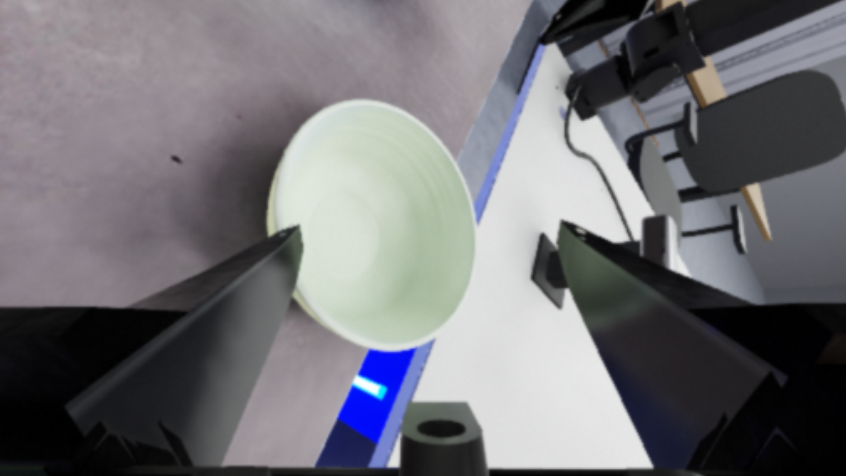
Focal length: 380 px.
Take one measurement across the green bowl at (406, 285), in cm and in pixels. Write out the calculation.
True size: about 13.2 cm
Edge pixels: (325, 107), (422, 344)
Size in pixels = sqrt((422 - 325)^2 + (344 - 107)^2) = 256 px
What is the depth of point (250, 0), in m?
0.244
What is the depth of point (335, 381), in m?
0.221
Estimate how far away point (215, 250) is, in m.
0.195
